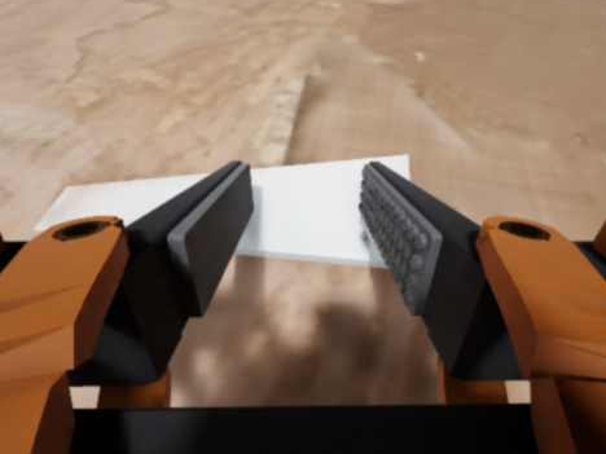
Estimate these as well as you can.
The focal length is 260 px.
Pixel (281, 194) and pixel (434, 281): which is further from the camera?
pixel (281, 194)
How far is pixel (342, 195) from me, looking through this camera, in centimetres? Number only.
11.8
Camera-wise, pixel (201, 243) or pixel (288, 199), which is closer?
pixel (201, 243)
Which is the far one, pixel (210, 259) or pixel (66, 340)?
pixel (210, 259)
